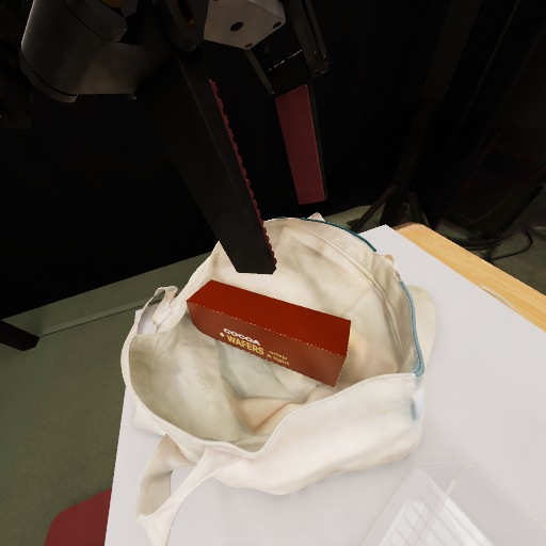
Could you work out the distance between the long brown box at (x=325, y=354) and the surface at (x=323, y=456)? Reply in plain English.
Looks like 7.0 centimeters.
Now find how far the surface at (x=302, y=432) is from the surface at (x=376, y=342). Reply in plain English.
approx 13.9 centimeters
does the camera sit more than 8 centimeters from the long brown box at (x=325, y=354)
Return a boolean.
True
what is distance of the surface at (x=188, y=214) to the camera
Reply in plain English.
Roughly 122.5 centimeters from the viewpoint.
